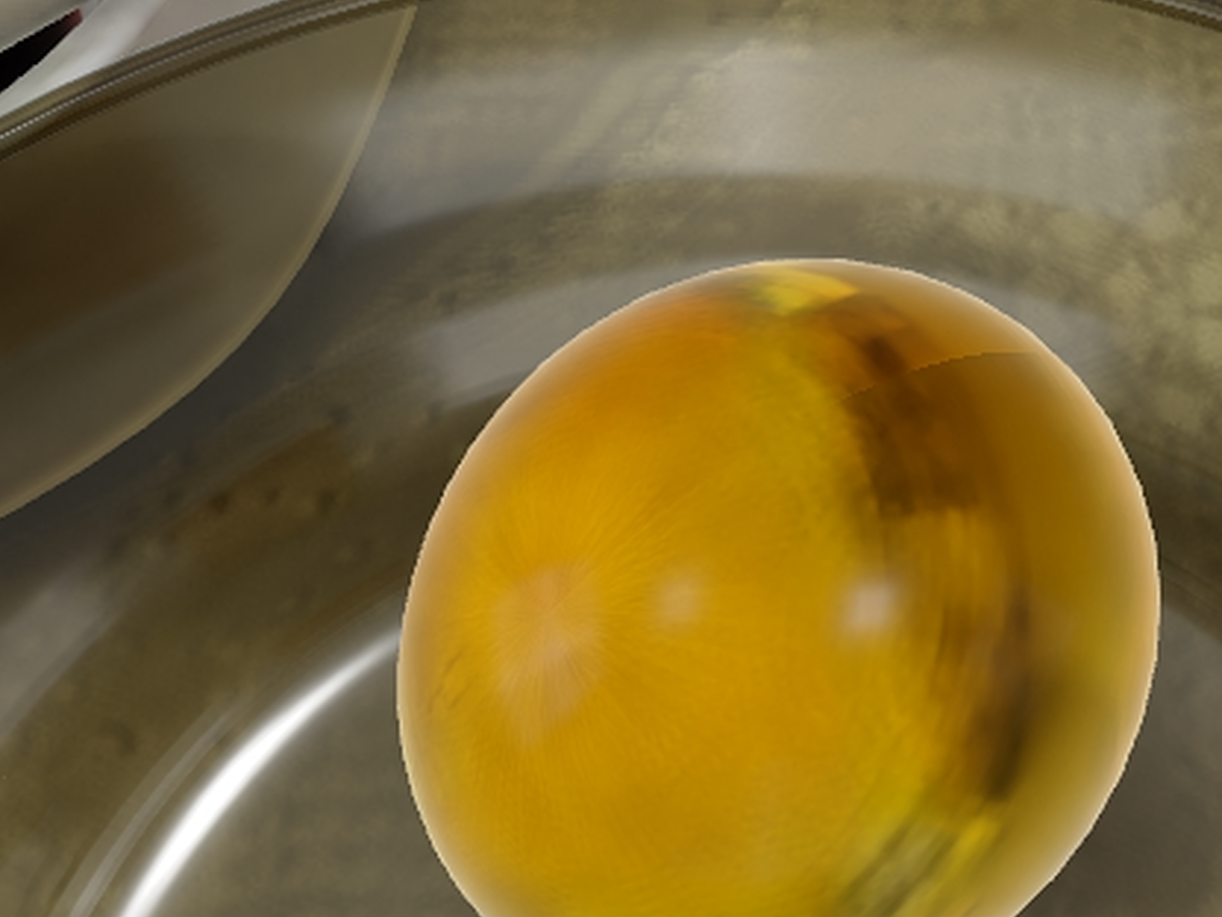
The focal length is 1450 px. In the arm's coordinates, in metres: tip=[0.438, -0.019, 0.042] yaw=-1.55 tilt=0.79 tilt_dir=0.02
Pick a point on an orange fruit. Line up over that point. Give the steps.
Orange fruit: at (856, 668)
Spot straight below the gripper: (747, 912)
Error right in the picture ≈ 0.009 m
Error up in the picture ≈ 0.017 m
Picture right, in the arm's axes = (cos(yaw), sin(yaw)) = (cos(-1.55), sin(-1.55)) = (0.021, -1.000)
Picture up, in the arm's axes = (-sin(yaw), cos(yaw)) = (1.000, 0.021)
Move = error right * picture right + error up * picture up = 0.009 * (0.021, -1.000) + 0.017 * (1.000, 0.021) = (0.017, -0.009) m
Target = tip + move = (0.438, -0.019) + (0.017, -0.009) = (0.455, -0.028) m
Distance to move = sqrt(0.017^2 + (-0.009)^2) = 0.019 m
Lined up already (within 0.02 m)? 0.019 < 0.02, so yes
